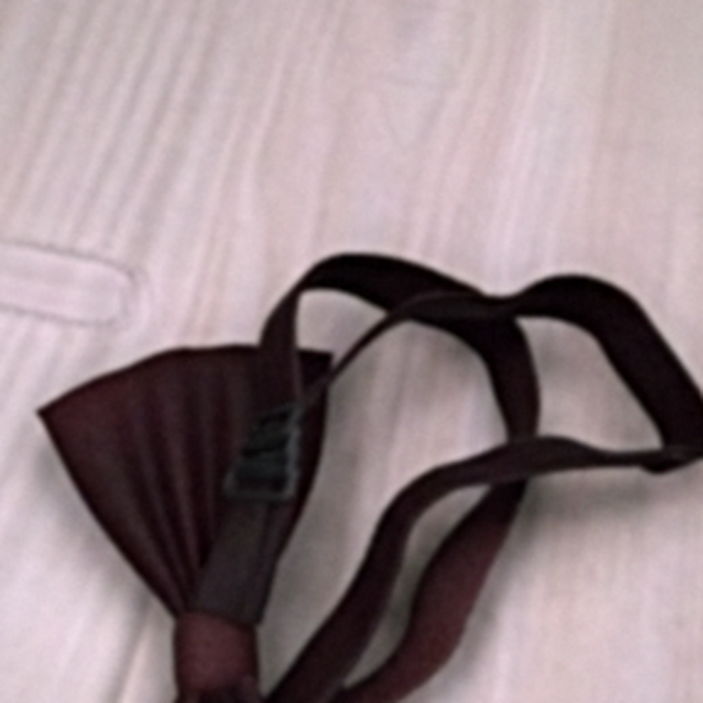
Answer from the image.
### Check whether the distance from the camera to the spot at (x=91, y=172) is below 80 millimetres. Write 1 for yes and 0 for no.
0

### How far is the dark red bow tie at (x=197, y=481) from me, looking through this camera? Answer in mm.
130

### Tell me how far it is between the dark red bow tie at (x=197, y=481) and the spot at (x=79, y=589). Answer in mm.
33

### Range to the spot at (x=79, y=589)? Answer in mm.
131

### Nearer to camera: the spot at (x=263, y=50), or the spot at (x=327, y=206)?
spot at (x=327, y=206)

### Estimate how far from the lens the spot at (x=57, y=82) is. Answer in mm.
207

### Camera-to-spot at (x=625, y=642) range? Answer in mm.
137

